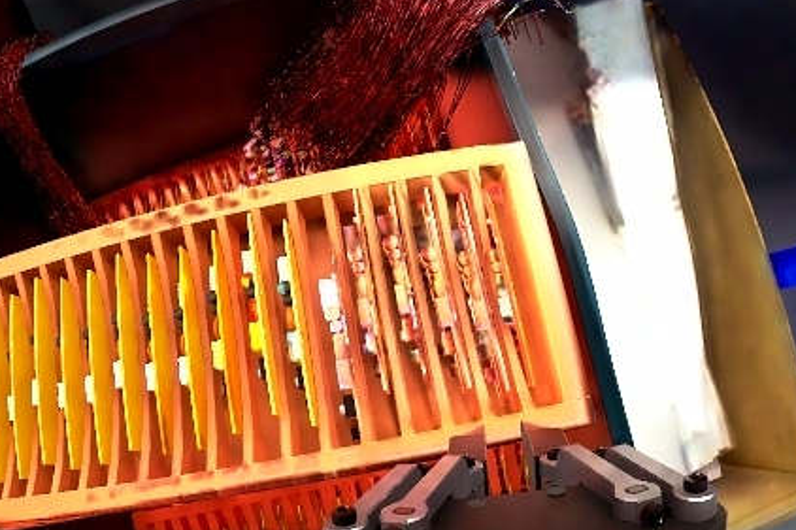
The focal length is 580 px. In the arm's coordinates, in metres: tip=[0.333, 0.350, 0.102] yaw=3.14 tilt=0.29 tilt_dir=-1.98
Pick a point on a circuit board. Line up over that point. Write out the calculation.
Circuit board: pixel (504, 298)
Going straight down, the gripper lands at: (495, 427)
Gap right in the picture ≈ 0.013 m
Gap up in the picture ≈ 0.061 m
Picture right, in the arm's axes = (cos(yaw), sin(yaw)) = (cos(3.14), sin(3.14)) = (-1.000, 0.002)
Picture up, in the arm's axes = (-sin(yaw), cos(yaw)) = (-0.002, -1.000)
Move = gap right × picture right + gap up × picture up = 0.013 × (-1.000, 0.002) + 0.061 × (-0.002, -1.000) = (-0.013, -0.061) m
Goal = tip + move = (0.333, 0.350) + (-0.013, -0.061) = (0.320, 0.289) m
Length of the move = √((-0.013)² + (-0.061)²) = 0.062 m
Already lined up (within 0.02 m)? 0.062 ≥ 0.02, so no
